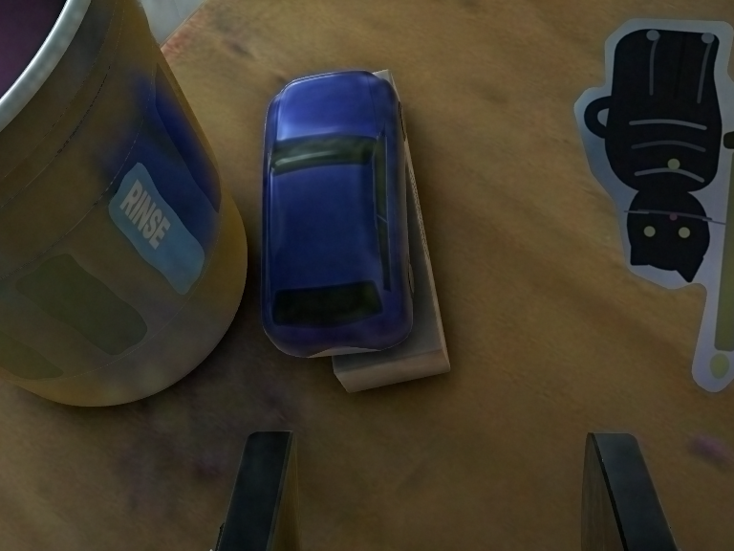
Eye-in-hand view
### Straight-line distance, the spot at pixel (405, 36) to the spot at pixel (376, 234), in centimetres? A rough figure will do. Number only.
8

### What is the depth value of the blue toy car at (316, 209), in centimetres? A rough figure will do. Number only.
24

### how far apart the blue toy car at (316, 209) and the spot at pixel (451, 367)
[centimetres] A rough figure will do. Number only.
5

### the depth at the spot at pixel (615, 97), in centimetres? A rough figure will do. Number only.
28

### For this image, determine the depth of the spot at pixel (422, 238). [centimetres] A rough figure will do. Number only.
26

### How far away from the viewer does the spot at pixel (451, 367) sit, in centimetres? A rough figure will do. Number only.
26

